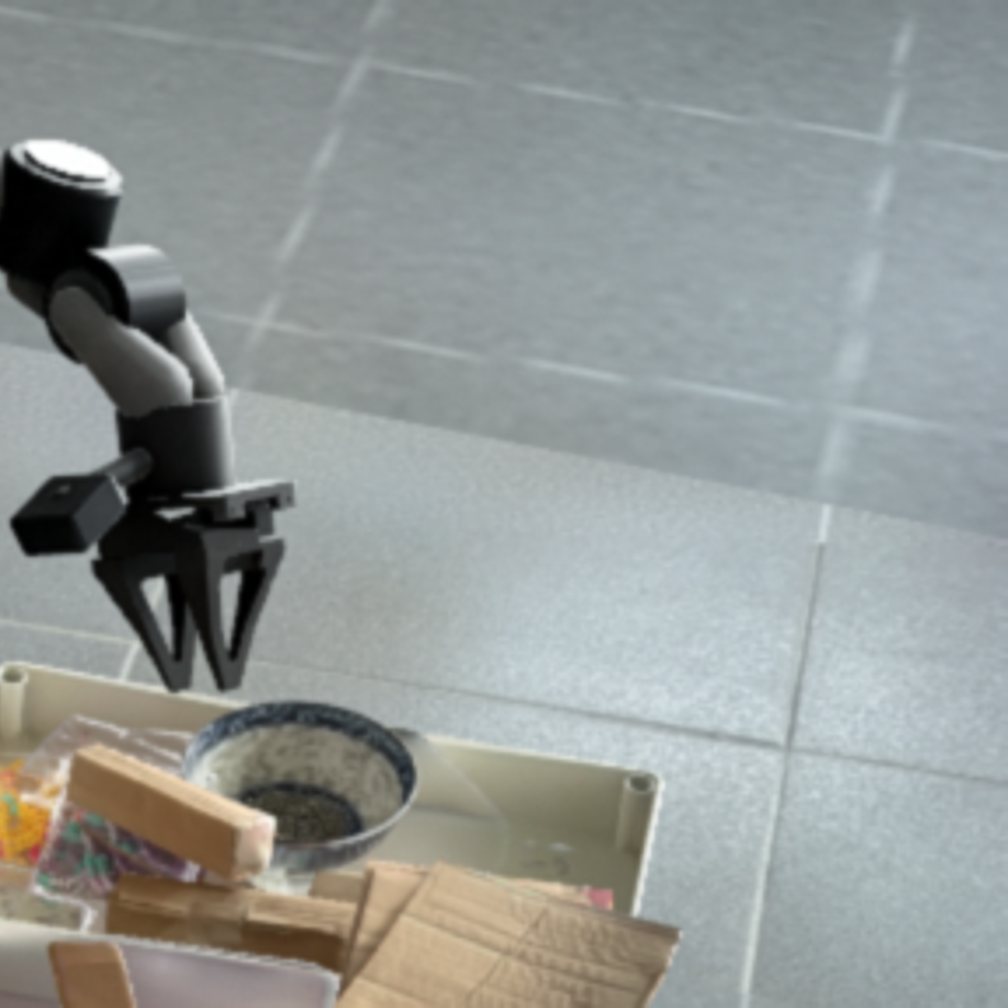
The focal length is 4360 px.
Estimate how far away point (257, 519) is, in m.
2.190
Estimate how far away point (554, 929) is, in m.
1.998
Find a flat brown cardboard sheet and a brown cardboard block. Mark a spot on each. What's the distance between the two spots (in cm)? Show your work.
Flat brown cardboard sheet: at (386, 890), depth ≈ 202.5 cm
Brown cardboard block: at (166, 820), depth ≈ 213.5 cm
Gap in the image plane ≈ 10.4 cm
Depth gap = 213.5 - 202.5 = 11.0 cm
Distance = sqrt(gap in the image plane^2 + depth gap^2) = sqrt(10.4^2 + 11.0^2) = 15.1 cm
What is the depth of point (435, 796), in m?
2.241
